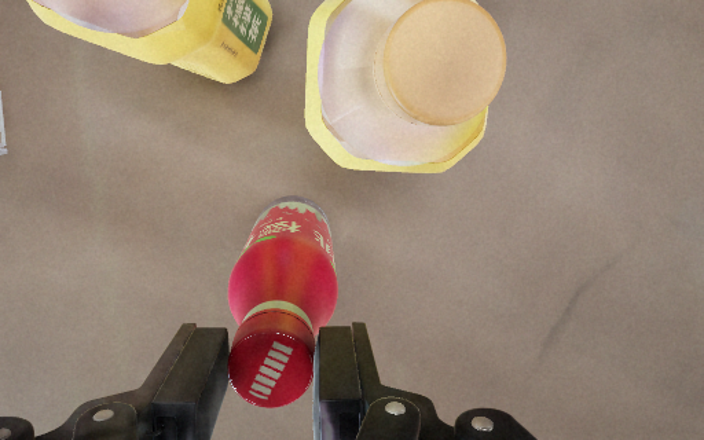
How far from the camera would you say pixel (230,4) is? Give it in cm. 19.5 cm
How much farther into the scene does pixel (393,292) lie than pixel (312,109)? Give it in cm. 19.3 cm
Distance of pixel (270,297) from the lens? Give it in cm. 17.9 cm
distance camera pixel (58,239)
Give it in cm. 33.2 cm
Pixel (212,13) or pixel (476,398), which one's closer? Pixel (212,13)
